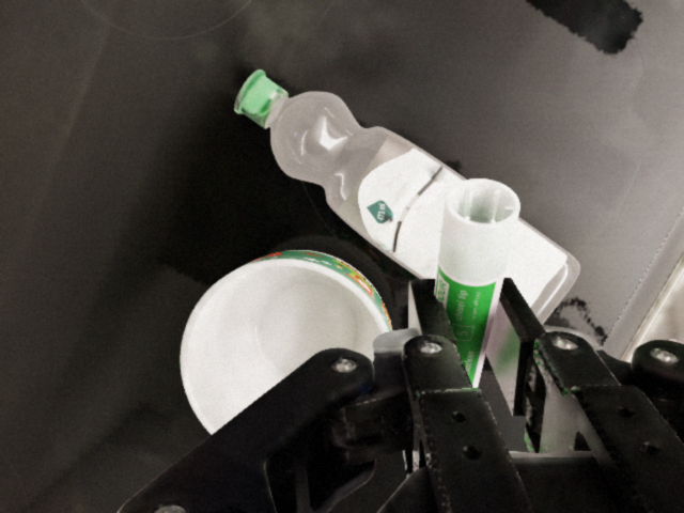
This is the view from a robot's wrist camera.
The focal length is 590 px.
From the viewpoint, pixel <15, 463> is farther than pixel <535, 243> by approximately 109 millimeters.
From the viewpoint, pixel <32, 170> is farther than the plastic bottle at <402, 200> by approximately 74 millimeters.
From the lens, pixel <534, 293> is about 343 millimeters away.
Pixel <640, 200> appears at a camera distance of 383 millimeters.
